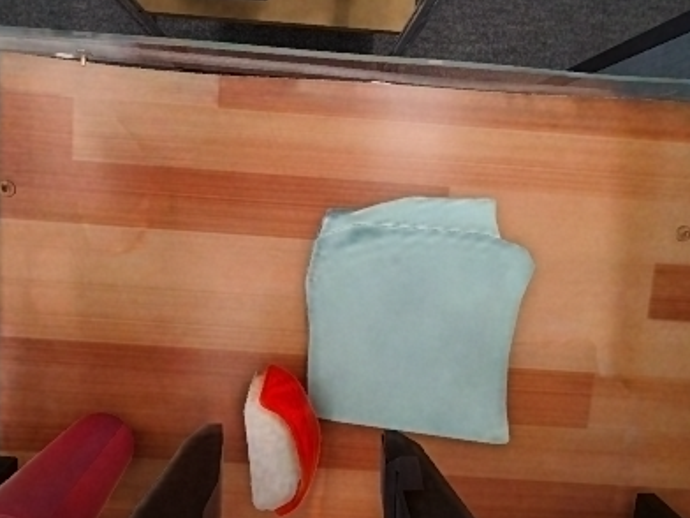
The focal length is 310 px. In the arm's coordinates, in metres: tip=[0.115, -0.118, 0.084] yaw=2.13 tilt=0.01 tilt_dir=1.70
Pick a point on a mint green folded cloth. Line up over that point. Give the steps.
Mint green folded cloth: pixel (437, 261)
Going straight down, the gripper lands at: (304, 377)
Offset right in the picture ≈ 0.064 m
Offset up in the picture ≈ 0.060 m
Picture right, in the arm's axes = (cos(yaw), sin(yaw)) = (cos(2.13), sin(2.13)) = (-0.531, 0.848)
Picture up, in the arm's axes = (-sin(yaw), cos(yaw)) = (-0.848, -0.531)
Move = offset right × picture right + offset up × picture up = 0.064 × (-0.531, 0.848) + 0.060 × (-0.848, -0.531) = (-0.085, 0.022) m
Target = tip + move = (0.115, -0.118) + (-0.085, 0.022) = (0.030, -0.096) m
Distance to move = √((-0.085)² + 0.022²) = 0.088 m
Lined up before moving (within 0.02 m)? 0.088 ≥ 0.02, so no
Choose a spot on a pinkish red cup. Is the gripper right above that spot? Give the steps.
Pinkish red cup: pixel (90, 471)
Going straight down, the gripper lands at: (304, 377)
Offset right in the picture ≈ -0.087 m
Offset up in the picture ≈ -0.021 m
Picture right, in the arm's axes = (cos(yaw), sin(yaw)) = (cos(2.13), sin(2.13)) = (-0.531, 0.848)
Picture up, in the arm's axes = (-sin(yaw), cos(yaw)) = (-0.848, -0.531)
Move = offset right × picture right + offset up × picture up = -0.087 × (-0.531, 0.848) + (-0.021) × (-0.848, -0.531) = (0.064, -0.063) m
Target = tip + move = (0.115, -0.118) + (0.064, -0.063) = (0.179, -0.181) m
Distance to move = √(0.064² + (-0.063)²) = 0.090 m
Lined up (within 0.02 m)? 0.090 ≥ 0.02, so no
